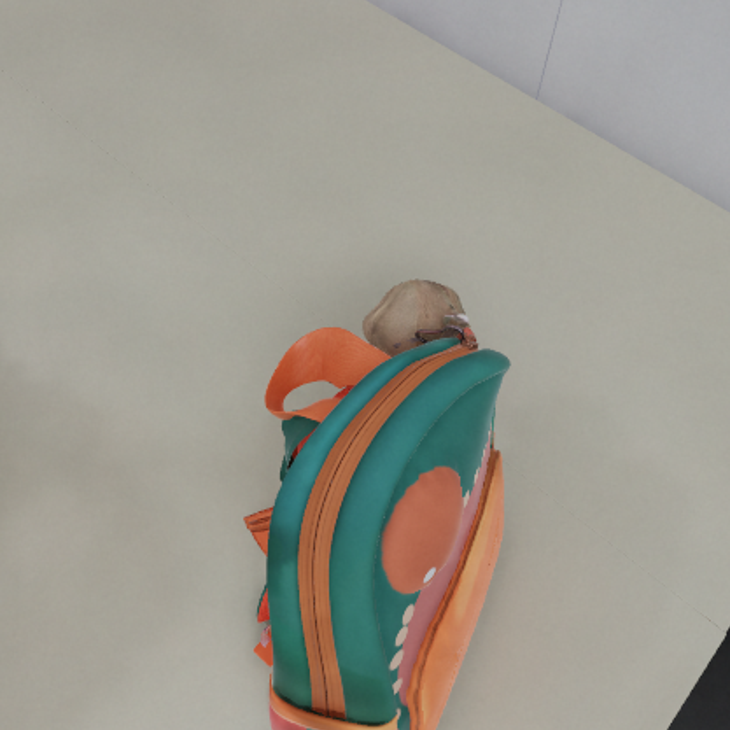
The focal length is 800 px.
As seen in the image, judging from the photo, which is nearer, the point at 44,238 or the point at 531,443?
the point at 531,443

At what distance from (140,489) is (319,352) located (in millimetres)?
250

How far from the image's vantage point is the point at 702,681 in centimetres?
128.3

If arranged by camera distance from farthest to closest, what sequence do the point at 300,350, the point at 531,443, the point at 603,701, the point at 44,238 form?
1. the point at 44,238
2. the point at 531,443
3. the point at 603,701
4. the point at 300,350

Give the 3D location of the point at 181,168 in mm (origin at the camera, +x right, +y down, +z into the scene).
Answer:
(-190, -203, 840)

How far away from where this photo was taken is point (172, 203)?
813mm

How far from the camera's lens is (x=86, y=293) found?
0.747 meters

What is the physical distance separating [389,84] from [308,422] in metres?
0.617

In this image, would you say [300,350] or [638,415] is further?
[638,415]

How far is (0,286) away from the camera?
0.748 meters

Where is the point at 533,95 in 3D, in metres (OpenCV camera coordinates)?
(0.198, -0.317, 0.935)

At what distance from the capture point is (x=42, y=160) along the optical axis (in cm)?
83.9

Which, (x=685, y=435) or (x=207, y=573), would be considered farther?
(x=685, y=435)

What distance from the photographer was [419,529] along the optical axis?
387mm

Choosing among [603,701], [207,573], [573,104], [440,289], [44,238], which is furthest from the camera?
[573,104]

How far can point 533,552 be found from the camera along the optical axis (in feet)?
2.044

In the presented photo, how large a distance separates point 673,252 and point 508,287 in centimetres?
18.1

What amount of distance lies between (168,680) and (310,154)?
1.766ft

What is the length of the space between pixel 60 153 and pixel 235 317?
0.286 meters

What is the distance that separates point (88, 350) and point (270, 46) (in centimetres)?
45.9

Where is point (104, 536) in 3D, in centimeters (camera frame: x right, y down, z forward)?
(-19.8, 13.1, 62.1)

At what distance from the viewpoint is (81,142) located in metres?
0.856

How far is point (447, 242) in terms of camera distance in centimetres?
79.8
